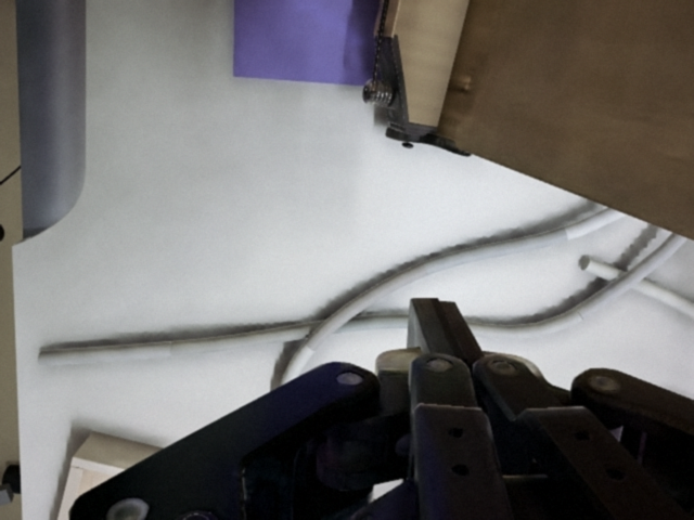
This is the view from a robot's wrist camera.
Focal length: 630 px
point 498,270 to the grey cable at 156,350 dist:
183 millimeters.
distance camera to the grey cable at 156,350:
321 millimeters.
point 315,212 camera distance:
316 millimeters.
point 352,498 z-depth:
119 millimeters.
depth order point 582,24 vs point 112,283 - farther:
Point 112,283.
